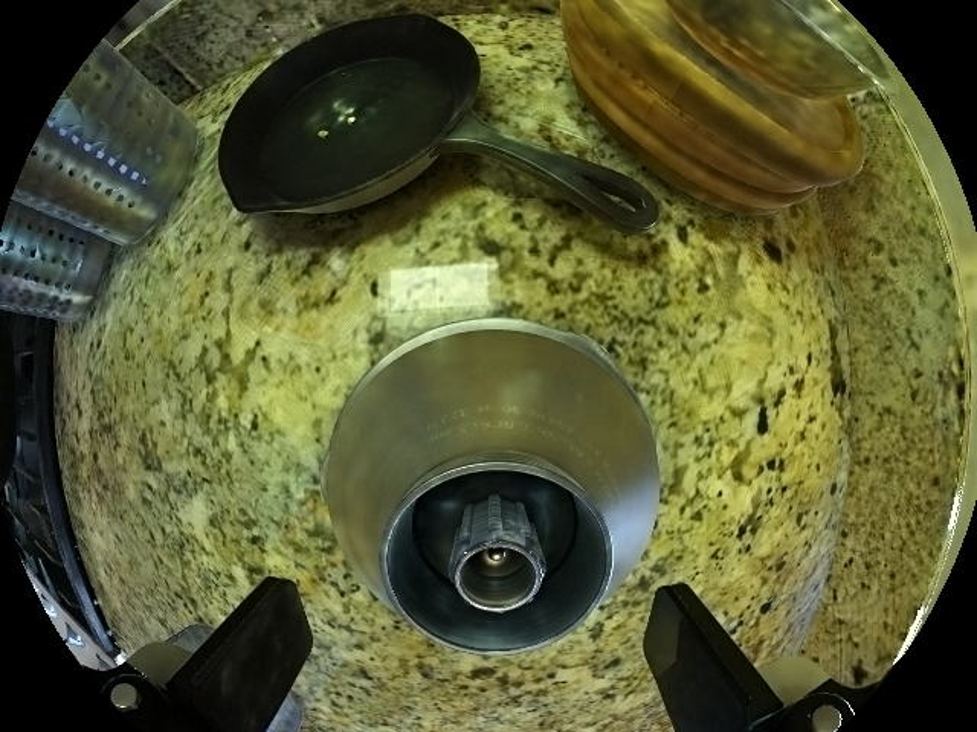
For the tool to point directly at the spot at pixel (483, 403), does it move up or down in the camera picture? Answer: up
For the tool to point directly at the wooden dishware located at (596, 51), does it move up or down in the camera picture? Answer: up
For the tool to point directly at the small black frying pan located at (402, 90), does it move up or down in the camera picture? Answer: up
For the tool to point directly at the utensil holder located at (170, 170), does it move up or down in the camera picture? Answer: up
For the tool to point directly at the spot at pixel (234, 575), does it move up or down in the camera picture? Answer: down
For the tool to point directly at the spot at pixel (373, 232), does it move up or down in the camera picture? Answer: up
